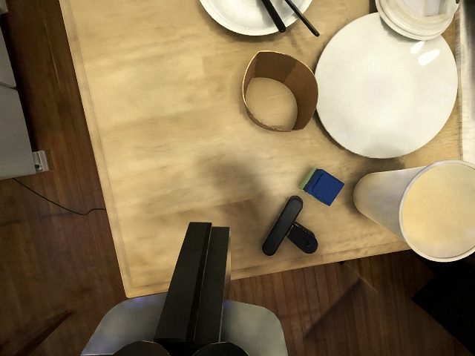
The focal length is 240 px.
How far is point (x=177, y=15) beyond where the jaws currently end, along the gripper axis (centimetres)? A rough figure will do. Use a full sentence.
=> In the pointing direction, the distance still to close between the jaws and point (x=177, y=15) is 29 cm.
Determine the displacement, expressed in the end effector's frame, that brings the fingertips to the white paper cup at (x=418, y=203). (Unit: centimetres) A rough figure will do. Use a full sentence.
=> Move the gripper 22 cm right, 8 cm down and 18 cm forward.
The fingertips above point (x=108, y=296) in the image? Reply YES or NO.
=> YES.
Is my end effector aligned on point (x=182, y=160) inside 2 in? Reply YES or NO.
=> NO
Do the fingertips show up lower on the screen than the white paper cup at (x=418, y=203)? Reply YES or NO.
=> YES.
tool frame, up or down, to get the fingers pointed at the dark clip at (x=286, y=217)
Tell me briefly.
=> It's down.
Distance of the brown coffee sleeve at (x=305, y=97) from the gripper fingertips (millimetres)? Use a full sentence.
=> The brown coffee sleeve at (x=305, y=97) is located 245 mm from the end effector's fingertips.
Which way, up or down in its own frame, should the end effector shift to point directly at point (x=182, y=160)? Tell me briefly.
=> The gripper should go down.
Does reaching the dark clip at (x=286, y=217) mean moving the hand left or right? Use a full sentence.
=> For alignment with the dark clip at (x=286, y=217), the direction of travel is right.
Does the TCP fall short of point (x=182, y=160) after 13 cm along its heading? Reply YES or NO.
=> YES
